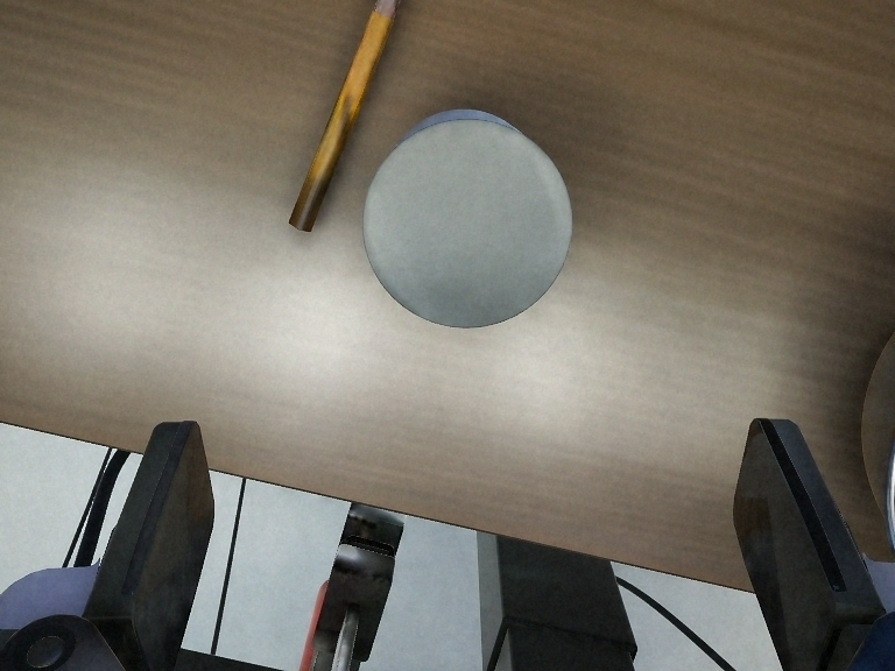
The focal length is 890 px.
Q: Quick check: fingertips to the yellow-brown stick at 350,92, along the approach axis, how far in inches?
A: 4.1
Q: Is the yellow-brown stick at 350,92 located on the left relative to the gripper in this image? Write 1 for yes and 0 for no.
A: 1
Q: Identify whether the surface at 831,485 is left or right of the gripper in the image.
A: right
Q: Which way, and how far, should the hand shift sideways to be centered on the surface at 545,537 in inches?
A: right by 1.0
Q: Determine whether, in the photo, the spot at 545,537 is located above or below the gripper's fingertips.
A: below
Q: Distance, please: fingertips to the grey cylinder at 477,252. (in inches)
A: 1.7
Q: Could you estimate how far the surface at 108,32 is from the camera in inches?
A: 9.2
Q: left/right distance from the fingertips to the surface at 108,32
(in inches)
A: left by 3.6
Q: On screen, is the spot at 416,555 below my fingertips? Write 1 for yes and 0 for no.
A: 1
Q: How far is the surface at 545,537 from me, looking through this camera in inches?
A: 10.7
